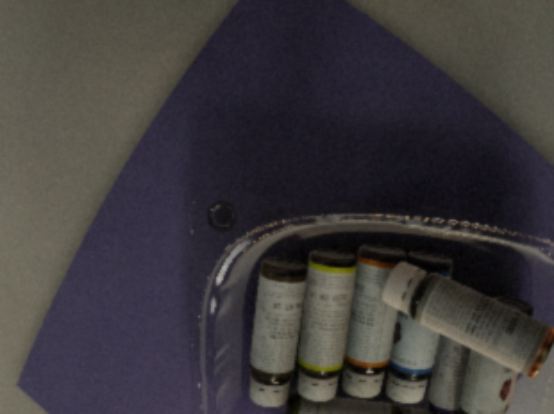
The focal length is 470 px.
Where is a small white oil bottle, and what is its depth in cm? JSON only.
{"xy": [524, 343], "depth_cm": 17.7}
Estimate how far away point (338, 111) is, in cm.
23.5
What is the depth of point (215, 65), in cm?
23.2
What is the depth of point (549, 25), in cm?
22.4
